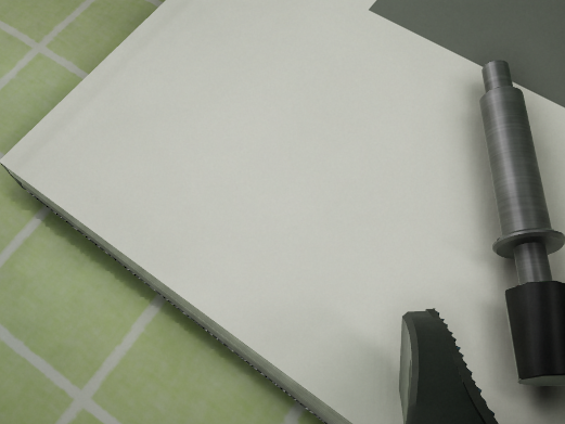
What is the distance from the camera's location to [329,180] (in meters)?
0.154

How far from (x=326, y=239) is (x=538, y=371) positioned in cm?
5.6

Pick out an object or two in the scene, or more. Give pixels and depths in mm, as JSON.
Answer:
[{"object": "spindle", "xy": [538, 356], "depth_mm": 120}]

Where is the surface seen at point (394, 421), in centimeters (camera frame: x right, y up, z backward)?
(2.5, -4.7, -12.9)

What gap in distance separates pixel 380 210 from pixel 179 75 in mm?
72

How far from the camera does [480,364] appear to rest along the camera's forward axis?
13.3 centimetres

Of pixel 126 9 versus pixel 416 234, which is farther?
pixel 126 9

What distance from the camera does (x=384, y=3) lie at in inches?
7.04

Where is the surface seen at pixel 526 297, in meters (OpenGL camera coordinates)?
(0.053, -0.019, -0.125)

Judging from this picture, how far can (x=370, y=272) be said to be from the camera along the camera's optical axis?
14.3cm

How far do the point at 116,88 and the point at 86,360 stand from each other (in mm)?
79

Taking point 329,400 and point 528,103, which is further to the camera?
point 528,103

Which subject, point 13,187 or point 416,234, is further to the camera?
point 13,187

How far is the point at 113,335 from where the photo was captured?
15.6cm

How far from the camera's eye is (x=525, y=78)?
0.165 metres

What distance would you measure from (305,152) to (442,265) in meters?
0.047

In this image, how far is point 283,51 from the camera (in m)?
0.173

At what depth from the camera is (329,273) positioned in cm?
14.3
